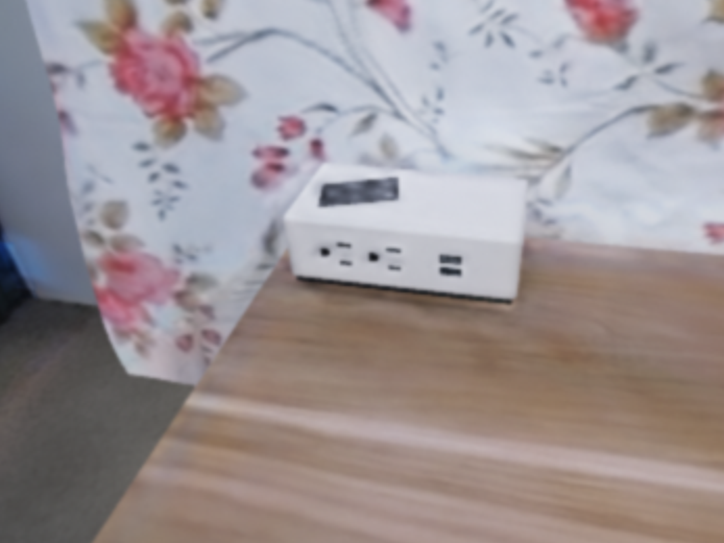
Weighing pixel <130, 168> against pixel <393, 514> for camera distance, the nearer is pixel <393, 514>.
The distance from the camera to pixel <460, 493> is 261 millimetres.
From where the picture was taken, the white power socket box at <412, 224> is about 336 millimetres away.
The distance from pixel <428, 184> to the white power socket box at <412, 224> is 46 millimetres.
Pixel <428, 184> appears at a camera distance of 370 millimetres.
